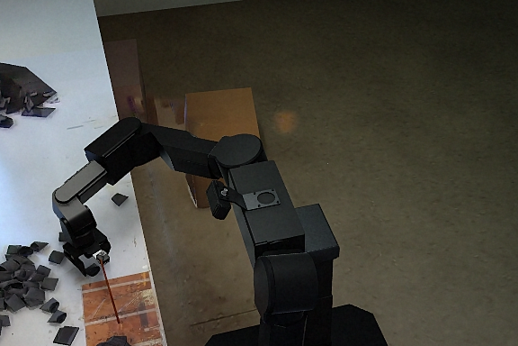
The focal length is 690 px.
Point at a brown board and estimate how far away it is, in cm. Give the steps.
Position in the image: (135, 300)
Edges: (84, 317), (154, 304)
Size in pixels = √((154 − 84)² + (317 − 304)²) = 71 px
Physical size ≈ 17.8 cm
Depth = focal length × physical size / size in pixels = 690 × 17.8 / 71 = 173.0 cm
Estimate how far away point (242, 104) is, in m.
3.161
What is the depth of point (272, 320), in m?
1.415
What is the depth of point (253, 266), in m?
1.515
